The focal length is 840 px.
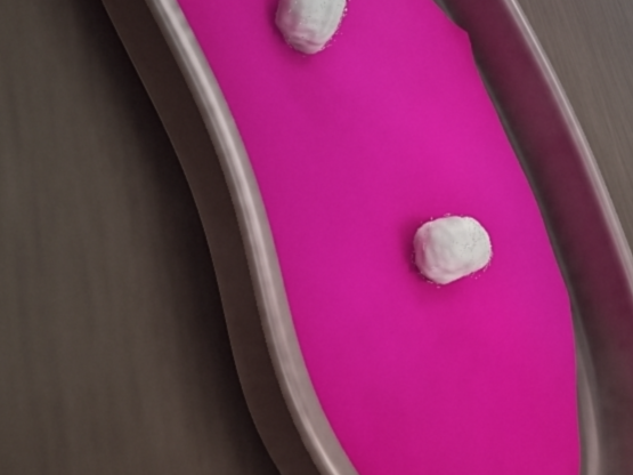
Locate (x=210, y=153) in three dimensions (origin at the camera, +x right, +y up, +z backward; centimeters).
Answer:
(-1.6, 1.3, -12.6)

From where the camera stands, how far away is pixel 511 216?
0.201 meters

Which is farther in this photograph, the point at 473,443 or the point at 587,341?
the point at 587,341

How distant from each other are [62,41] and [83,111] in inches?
0.47

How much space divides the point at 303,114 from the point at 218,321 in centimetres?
4.8

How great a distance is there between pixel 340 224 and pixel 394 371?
1.13 inches

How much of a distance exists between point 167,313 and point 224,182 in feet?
0.070

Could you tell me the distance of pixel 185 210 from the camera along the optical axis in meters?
0.135

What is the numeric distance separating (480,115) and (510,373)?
0.068 m

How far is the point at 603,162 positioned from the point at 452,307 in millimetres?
124

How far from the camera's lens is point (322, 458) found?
0.108 metres

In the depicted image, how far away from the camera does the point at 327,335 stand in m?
0.141

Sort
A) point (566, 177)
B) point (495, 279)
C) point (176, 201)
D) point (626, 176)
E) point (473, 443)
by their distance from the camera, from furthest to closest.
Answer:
point (626, 176)
point (566, 177)
point (495, 279)
point (473, 443)
point (176, 201)

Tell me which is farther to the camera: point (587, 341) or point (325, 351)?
point (587, 341)

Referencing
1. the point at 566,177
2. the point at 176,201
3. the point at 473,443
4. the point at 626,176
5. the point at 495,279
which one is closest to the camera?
the point at 176,201

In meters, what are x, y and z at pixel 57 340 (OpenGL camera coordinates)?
(-0.034, -0.014, -0.111)

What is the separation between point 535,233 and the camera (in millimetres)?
205

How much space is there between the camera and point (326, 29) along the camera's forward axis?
0.528 ft

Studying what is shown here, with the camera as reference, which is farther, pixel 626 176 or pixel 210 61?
pixel 626 176

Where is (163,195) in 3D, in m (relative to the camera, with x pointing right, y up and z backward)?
(-0.024, 0.007, -0.133)

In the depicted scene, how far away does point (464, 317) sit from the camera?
17.2 centimetres

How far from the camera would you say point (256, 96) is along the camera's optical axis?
5.97 inches

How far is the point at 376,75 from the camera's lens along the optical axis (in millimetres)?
184
